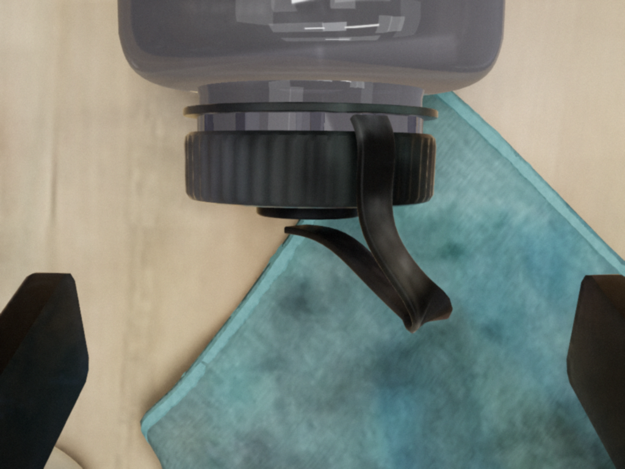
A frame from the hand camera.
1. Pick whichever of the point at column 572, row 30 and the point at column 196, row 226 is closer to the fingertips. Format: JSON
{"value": "point at column 196, row 226"}
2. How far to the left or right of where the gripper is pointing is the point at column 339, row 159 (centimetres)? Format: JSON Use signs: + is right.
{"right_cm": 0.3}
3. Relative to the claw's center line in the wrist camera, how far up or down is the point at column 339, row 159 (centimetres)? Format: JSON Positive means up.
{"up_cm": 1.3}
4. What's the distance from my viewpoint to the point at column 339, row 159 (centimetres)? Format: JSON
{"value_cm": 15.8}
